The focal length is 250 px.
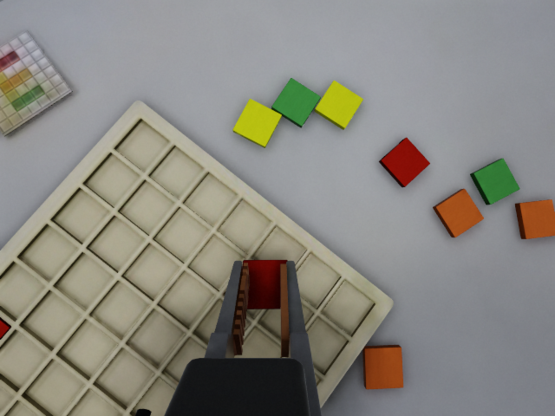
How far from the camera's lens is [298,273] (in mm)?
165

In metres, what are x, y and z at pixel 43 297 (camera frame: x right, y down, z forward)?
(-0.143, 0.055, 0.155)

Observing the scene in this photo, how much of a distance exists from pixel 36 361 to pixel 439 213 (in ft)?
0.892

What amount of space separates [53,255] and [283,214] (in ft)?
0.479

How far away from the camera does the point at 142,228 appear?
0.162 metres

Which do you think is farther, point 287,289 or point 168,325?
point 168,325

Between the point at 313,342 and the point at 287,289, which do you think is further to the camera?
the point at 313,342

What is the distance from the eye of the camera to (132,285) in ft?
0.514

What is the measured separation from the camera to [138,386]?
15.5 centimetres

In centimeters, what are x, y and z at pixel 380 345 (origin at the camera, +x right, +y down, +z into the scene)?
(6.8, 9.1, 16.7)

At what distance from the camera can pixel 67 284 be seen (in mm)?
157

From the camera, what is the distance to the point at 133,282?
15.9 centimetres

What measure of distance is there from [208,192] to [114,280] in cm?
7.8

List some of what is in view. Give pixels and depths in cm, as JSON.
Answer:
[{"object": "red square tile", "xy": [409, 163], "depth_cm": 17.4}, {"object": "green square tile", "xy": [298, 105], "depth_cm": 17.3}, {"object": "yellow square tile", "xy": [342, 107], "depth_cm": 17.4}, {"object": "orange square tile", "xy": [382, 374], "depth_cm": 16.2}]

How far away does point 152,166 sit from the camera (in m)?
0.163

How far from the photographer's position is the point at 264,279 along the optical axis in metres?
0.136

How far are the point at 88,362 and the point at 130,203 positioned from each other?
100 mm
